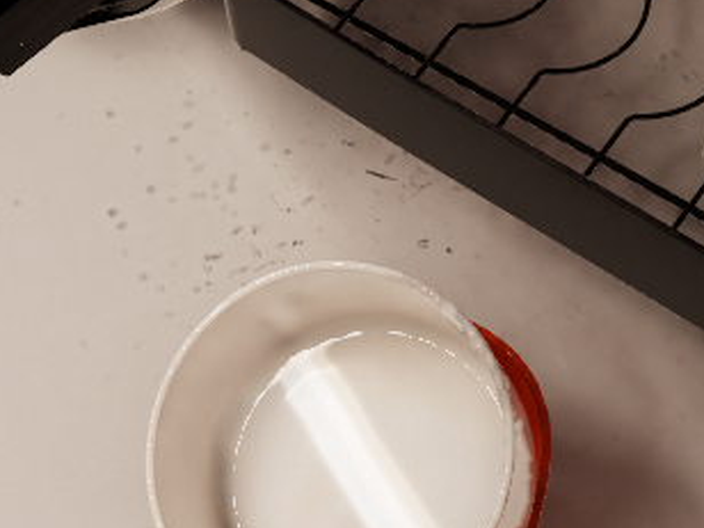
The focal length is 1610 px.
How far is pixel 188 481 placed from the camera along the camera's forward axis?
1.565ft

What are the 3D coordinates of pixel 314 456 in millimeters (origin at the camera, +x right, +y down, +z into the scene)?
(-12, 59, 490)

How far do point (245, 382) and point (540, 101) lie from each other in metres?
0.176

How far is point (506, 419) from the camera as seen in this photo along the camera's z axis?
42.8cm

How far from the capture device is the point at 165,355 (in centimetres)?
56.8

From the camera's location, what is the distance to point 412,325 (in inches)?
19.35

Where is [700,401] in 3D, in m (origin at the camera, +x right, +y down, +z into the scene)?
(0.117, 0.047, 0.554)

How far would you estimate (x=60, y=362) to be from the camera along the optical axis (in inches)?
22.39

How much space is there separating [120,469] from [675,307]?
7.66 inches

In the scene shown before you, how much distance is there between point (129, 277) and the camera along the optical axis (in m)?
0.582

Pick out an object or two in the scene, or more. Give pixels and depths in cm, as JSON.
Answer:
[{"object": "white bowl", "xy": [316, 513], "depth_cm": 48.5}]

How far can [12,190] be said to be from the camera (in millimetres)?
599

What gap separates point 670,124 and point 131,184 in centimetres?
19.8

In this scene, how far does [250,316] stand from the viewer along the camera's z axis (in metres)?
0.474
